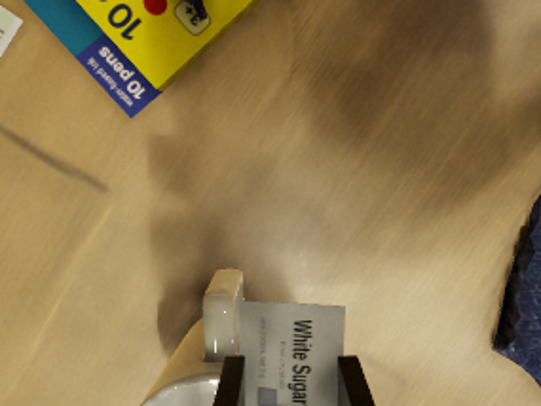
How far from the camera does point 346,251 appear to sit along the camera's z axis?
0.862ft

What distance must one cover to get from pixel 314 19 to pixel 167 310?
221 mm

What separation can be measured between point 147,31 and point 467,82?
0.211 m

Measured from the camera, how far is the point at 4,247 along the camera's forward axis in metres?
0.263

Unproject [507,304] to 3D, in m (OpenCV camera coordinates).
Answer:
(0.163, 0.067, 0.261)

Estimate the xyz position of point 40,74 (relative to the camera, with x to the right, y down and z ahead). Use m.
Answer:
(-0.150, -0.086, 0.239)

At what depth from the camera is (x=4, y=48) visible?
23.3cm

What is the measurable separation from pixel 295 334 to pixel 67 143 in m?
0.201

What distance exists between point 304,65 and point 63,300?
230 mm

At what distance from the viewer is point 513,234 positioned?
10.22 inches

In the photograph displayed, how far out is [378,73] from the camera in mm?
237

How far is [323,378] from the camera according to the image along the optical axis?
5.52 inches

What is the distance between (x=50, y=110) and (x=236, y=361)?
0.680 ft

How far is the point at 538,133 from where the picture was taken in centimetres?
24.5

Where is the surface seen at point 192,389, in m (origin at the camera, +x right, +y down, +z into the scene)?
(-0.052, 0.123, 0.271)

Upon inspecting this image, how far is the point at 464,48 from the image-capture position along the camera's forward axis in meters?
0.233

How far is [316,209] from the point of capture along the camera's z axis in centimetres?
25.7
